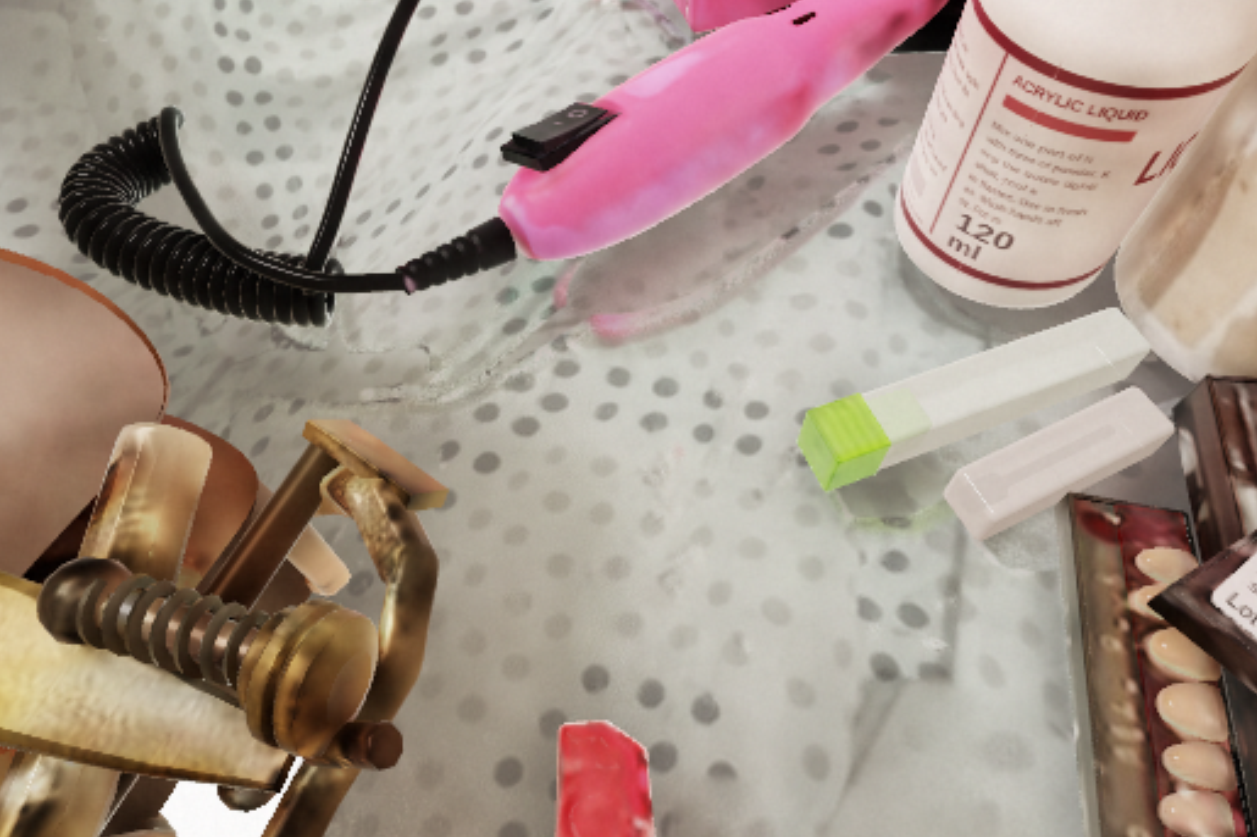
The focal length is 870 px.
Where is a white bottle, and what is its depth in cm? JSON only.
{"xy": [1055, 3], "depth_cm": 13.2}
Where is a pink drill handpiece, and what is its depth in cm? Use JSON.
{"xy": [701, 96], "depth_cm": 17.5}
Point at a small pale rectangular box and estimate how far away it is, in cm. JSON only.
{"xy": [1053, 455], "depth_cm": 15.2}
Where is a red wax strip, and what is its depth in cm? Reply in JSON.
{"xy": [599, 813], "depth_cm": 12.6}
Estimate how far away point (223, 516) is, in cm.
12.8
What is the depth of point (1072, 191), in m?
0.151
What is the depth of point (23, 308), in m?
0.105
